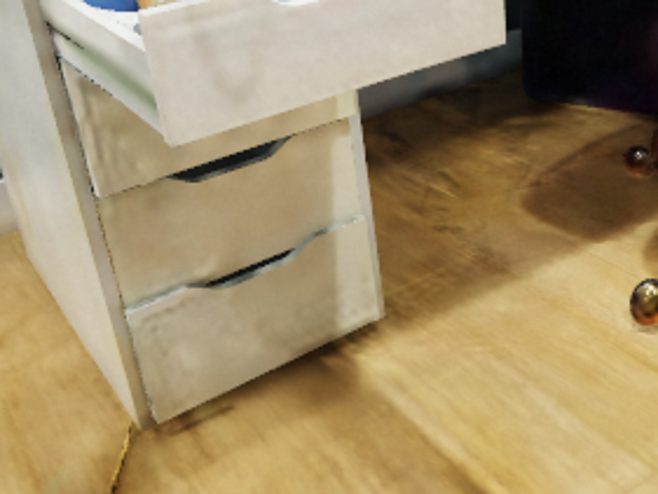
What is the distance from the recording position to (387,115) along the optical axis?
2.033m

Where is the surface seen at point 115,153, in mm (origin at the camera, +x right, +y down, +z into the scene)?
(-226, -104, 1002)

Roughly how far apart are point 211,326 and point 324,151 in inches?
10.09

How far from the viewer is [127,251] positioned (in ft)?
3.518

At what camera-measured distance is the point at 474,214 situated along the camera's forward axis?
1.567m

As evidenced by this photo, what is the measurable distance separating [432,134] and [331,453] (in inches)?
37.69

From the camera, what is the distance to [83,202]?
1.023 metres

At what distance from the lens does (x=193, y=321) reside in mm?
1136

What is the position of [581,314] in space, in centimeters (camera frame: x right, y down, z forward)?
(35.8, 9.5, 126.2)

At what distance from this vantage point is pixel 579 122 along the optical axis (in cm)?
185.4

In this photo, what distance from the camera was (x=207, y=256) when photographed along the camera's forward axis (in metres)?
1.126

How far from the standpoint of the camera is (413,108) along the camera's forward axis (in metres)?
2.051
